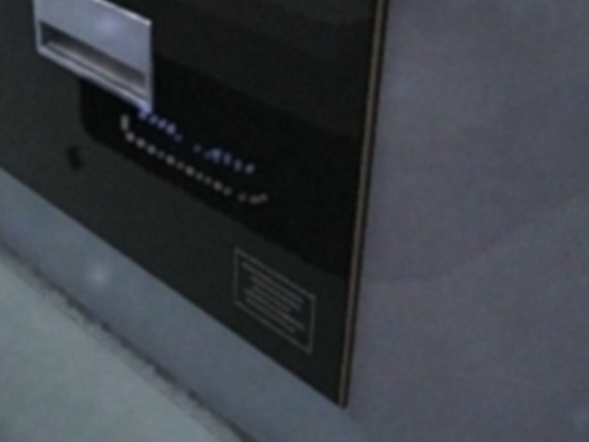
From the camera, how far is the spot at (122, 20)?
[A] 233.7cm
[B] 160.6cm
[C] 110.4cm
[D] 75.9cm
[D]
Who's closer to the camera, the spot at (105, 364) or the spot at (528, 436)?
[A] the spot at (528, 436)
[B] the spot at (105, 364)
[A]
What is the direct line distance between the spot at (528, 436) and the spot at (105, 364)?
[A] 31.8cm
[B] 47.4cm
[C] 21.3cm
[B]
